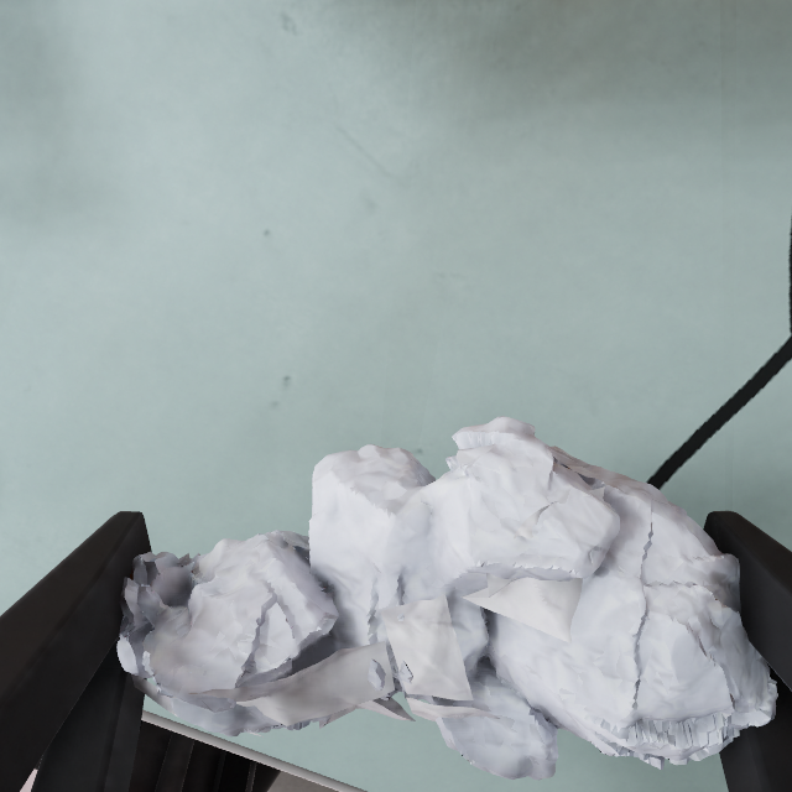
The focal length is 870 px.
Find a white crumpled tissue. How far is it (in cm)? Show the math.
Position in the image: (456, 600)
Edge pixels: (210, 552), (747, 634)
Span in the image = sqrt((747 - 210)^2 + (634 - 552)^2) = 543 px
True span ≈ 5.9 cm
Depth = focal length * true span / span in the image = 870 * 5.9 / 543 = 9.5 cm
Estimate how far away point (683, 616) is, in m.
0.09
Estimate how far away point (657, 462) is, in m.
0.17
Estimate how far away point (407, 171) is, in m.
0.14
